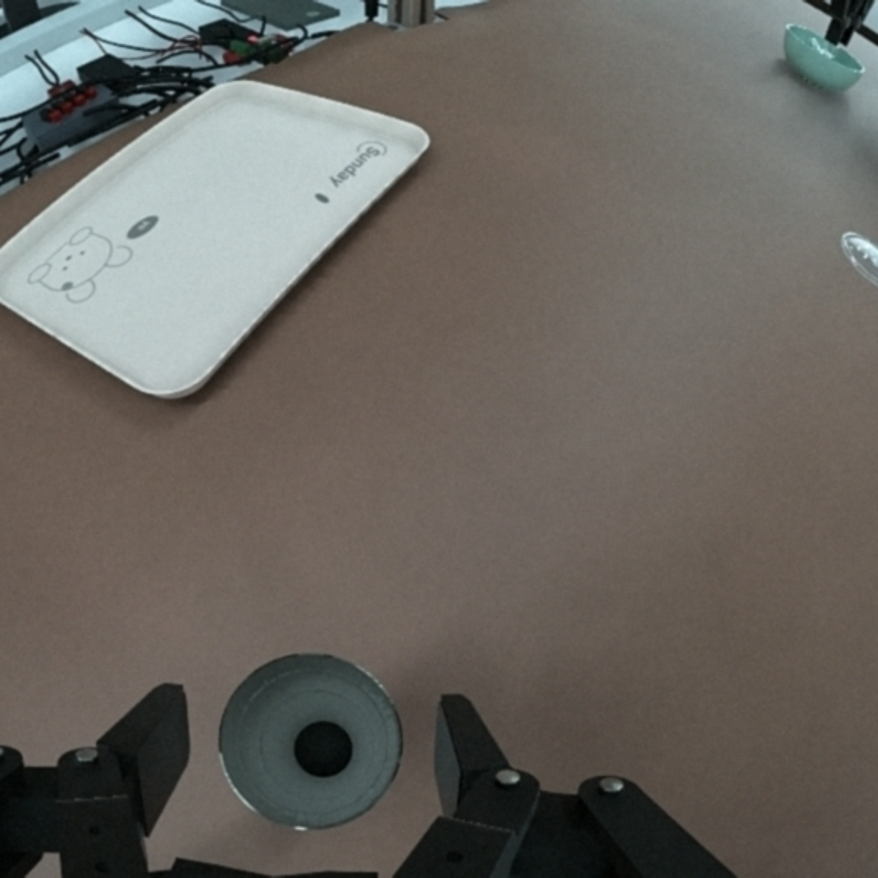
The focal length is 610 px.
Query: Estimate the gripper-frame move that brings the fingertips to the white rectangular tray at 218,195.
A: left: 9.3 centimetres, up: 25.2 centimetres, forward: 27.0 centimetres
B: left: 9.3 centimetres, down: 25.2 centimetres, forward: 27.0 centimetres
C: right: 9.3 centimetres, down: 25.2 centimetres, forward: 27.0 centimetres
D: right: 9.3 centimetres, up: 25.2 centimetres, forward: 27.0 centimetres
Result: A
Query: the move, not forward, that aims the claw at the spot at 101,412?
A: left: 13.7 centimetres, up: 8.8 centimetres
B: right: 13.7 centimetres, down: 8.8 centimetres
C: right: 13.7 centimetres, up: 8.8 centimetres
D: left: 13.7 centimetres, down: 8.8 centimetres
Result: A
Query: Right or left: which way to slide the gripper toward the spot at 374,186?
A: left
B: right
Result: B
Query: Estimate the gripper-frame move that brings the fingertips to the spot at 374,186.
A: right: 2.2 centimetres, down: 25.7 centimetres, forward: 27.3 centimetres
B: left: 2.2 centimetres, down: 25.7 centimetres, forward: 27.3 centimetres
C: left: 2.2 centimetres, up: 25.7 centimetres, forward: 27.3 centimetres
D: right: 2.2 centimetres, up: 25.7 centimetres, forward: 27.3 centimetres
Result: D
